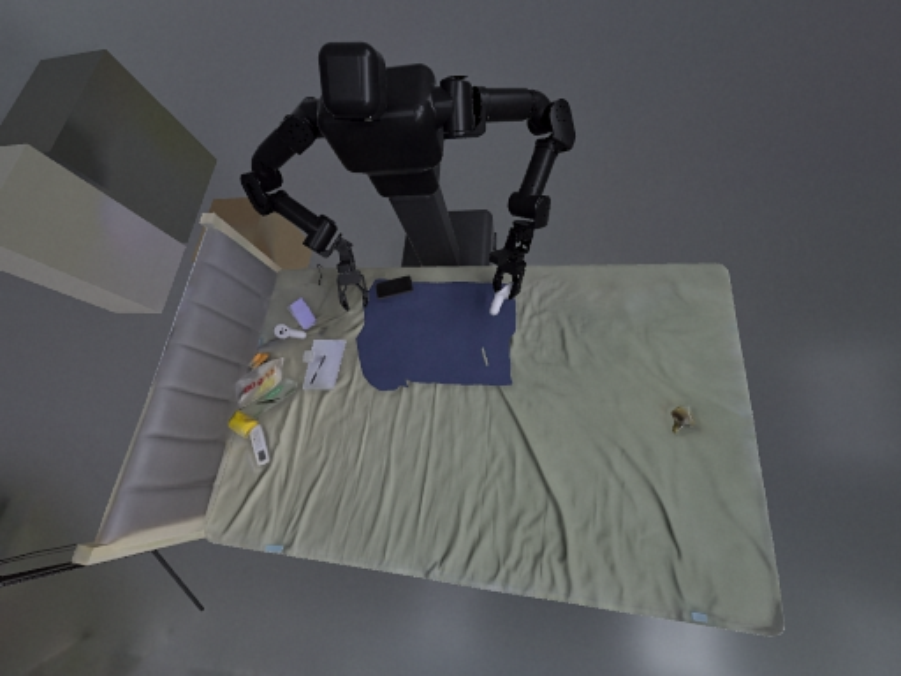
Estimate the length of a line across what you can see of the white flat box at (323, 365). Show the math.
True size ≈ 21.5 cm
Endpoints: (318, 389), (330, 339)
Size in the image = √((330 − 318)² + (389 − 339)²) = 51 px
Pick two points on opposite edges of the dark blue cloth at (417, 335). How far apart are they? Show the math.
True size ≈ 63.9 cm
Endpoints: (359, 333), (509, 339)
Size in the image = √((509 − 359)² + (339 − 333)²) = 150 px
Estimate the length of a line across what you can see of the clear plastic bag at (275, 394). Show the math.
True size ≈ 24.5 cm
Endpoints: (247, 415), (295, 380)
Size in the image = √((295 − 247)² + (415 − 380)²) = 59 px
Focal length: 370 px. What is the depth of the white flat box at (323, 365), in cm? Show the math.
Depth = focal length × true size / size in the image = 370 × 21.5 / 51 = 156.0 cm
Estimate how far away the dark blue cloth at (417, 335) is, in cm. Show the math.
Depth = focal length × true size / size in the image = 370 × 63.9 / 150 = 157.6 cm
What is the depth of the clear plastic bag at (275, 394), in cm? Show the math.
Depth = focal length × true size / size in the image = 370 × 24.5 / 59 = 153.6 cm
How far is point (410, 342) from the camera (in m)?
1.51
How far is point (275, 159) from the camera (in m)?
1.18
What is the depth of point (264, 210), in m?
1.27
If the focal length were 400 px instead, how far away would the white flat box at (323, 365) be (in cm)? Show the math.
Depth = focal length × true size / size in the image = 400 × 21.5 / 51 = 168.6 cm
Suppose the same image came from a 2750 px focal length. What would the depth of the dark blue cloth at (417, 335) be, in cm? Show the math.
Depth = focal length × true size / size in the image = 2750 × 63.9 / 150 = 1171.5 cm
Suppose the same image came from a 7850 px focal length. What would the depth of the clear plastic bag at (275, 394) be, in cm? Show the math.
Depth = focal length × true size / size in the image = 7850 × 24.5 / 59 = 3259.7 cm
